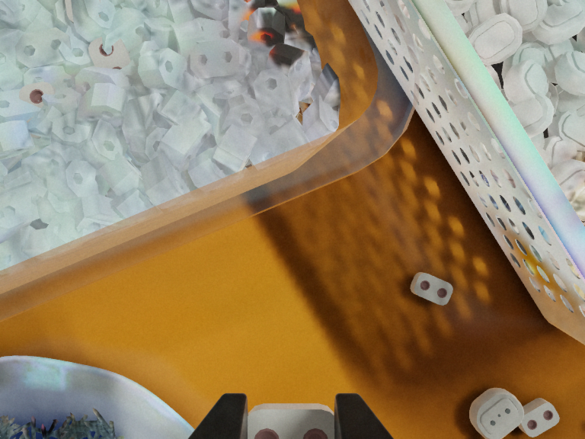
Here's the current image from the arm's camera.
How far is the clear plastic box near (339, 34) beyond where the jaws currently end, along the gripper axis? 7.6 cm
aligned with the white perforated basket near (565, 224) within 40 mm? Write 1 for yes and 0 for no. 0
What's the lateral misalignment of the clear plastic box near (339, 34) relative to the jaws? 1.4 cm to the right
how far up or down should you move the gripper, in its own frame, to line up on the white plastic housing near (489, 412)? 10.5 cm down
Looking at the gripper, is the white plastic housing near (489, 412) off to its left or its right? Right
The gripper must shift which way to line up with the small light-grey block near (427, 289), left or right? Right
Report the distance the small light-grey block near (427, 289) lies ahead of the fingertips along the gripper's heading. 14.4 cm
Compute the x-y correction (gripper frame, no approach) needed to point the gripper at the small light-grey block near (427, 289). 6.3 cm to the right / 5.8 cm down
